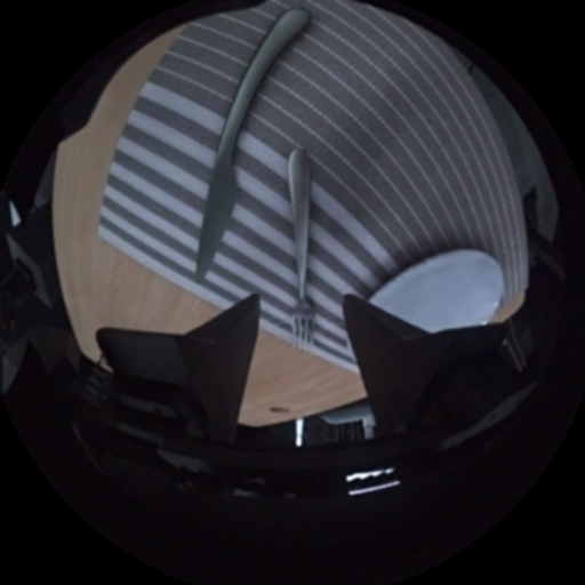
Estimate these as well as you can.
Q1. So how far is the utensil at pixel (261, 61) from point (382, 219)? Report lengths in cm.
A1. Approximately 13.4 centimeters

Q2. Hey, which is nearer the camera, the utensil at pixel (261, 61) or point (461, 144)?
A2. The utensil at pixel (261, 61)

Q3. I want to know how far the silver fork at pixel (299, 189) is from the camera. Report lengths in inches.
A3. Approximately 4.9 inches

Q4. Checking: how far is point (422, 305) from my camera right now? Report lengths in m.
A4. Approximately 0.195 meters

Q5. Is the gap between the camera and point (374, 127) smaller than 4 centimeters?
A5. No

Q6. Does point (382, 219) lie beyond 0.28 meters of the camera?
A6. No

